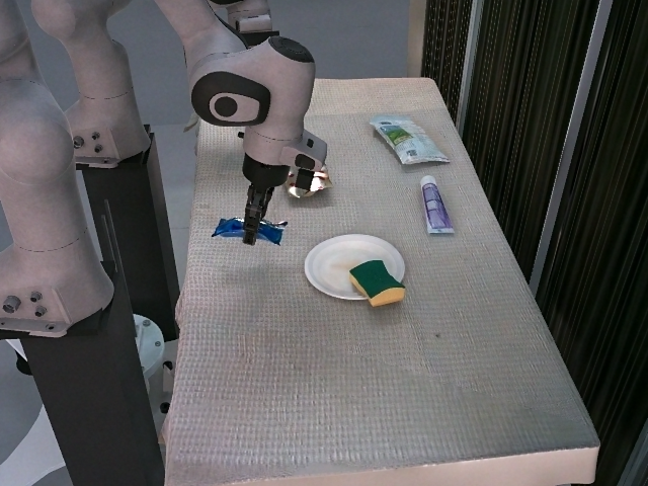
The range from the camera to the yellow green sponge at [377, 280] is 116.4cm.
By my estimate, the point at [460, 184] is 146.5cm from the camera.
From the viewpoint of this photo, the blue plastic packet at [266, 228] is 120.1cm away.
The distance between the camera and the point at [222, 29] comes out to 105.1cm.
